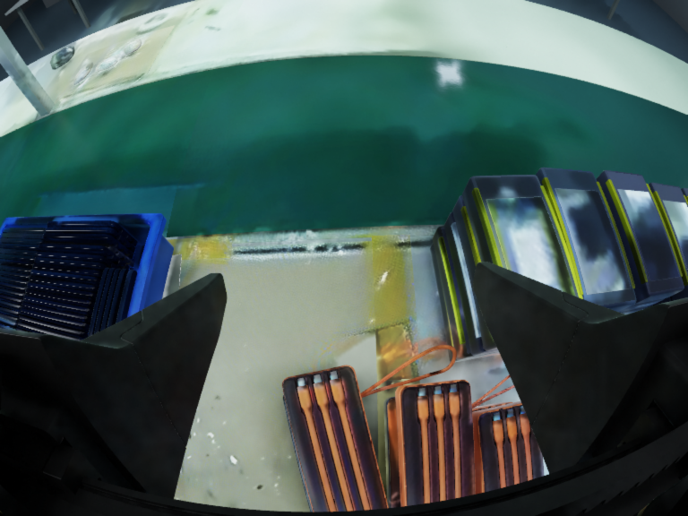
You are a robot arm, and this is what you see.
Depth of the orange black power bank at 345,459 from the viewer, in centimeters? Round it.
26

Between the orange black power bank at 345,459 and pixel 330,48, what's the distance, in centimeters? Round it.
68

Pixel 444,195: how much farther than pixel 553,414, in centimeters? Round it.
38

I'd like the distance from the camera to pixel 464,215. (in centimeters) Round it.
29

